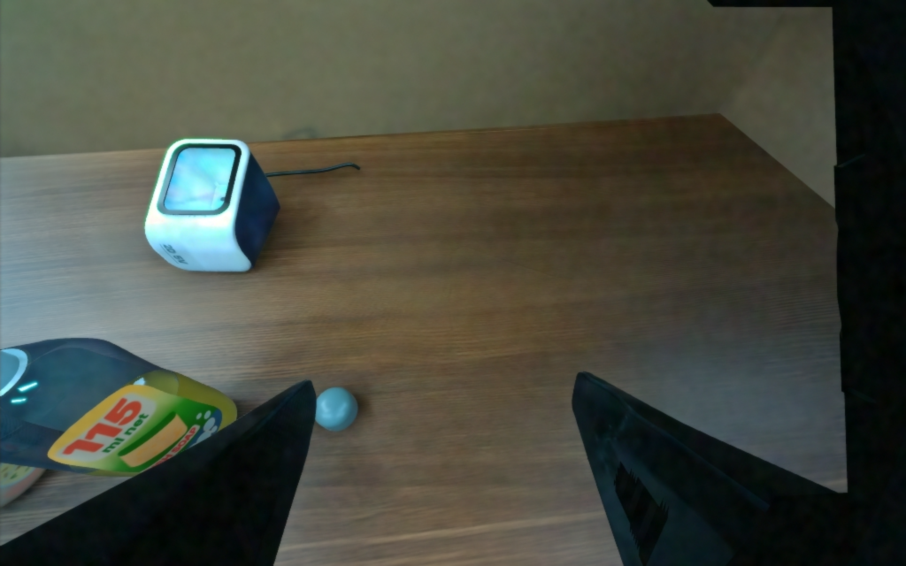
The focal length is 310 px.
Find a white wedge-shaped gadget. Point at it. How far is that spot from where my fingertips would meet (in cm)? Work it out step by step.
Where the fingertips would meet: pixel (447, 394), depth: about 10.4 cm
White wedge-shaped gadget: pixel (234, 211), depth: about 30.5 cm
Ahead = object depth - fingertip depth = 30.5 - 10.4 = 20.1 cm
Right of the fingertips: about -21.3 cm
Down from the fingertips: about -10.7 cm
Total distance = sqrt(ahead^2 + right^2 + down^2) = sqrt(20.1^2 + (-21.3)^2 + (-10.7)^2) = 31.2 cm
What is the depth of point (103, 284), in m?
0.332
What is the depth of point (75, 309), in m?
0.314
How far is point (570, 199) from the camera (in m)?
0.413
